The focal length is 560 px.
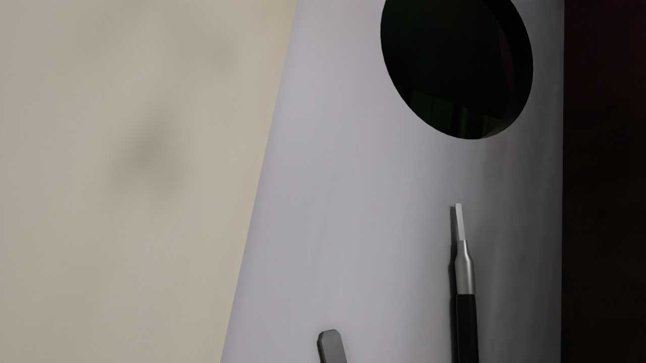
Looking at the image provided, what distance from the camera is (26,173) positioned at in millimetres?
88

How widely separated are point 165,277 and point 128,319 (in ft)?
0.044

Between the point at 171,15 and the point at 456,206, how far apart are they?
0.155 meters

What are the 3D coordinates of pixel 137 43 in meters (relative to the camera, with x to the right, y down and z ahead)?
(-0.036, -0.027, 0.109)

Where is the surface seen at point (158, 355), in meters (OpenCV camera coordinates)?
(-0.037, 0.039, 0.126)

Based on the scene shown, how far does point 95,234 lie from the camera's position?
10.3 centimetres

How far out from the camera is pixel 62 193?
0.095 m

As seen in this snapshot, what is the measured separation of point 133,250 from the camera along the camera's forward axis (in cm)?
11.4

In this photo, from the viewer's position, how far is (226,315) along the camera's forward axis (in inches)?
6.08

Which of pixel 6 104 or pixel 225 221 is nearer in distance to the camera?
pixel 6 104

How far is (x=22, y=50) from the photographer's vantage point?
85mm

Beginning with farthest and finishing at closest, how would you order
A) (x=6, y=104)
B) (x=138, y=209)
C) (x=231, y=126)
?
(x=231, y=126) → (x=138, y=209) → (x=6, y=104)

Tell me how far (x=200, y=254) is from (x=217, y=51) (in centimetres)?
5.0

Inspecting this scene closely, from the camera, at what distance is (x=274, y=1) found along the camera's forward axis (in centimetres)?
16.2

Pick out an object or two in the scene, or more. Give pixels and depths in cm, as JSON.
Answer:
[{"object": "slim black rod", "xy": [467, 267], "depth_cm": 22.9}]

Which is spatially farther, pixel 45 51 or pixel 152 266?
pixel 152 266

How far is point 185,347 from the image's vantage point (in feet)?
0.448
